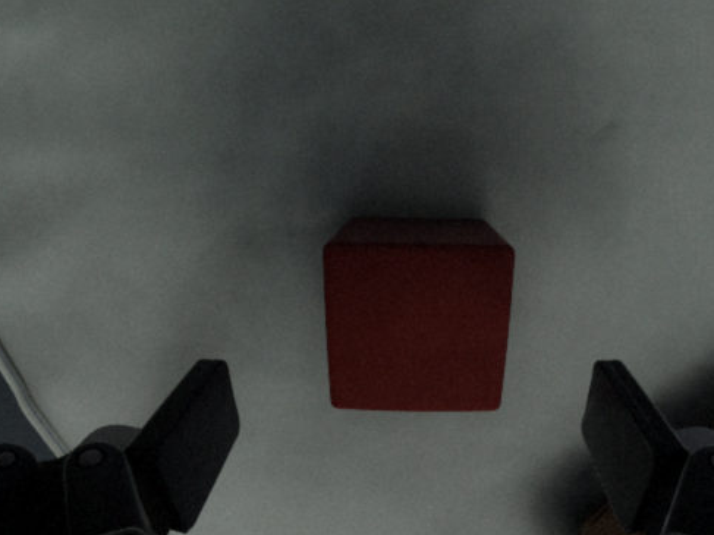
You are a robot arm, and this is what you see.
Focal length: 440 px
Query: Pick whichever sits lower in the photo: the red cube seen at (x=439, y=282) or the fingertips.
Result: the fingertips
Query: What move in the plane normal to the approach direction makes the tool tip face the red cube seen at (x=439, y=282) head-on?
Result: right: 0.008m and up: 0.023m
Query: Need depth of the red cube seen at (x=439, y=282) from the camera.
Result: 0.111m
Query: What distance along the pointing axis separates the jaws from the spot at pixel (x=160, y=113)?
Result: 0.059m
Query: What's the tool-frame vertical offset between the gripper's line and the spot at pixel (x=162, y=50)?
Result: up: 0.099m
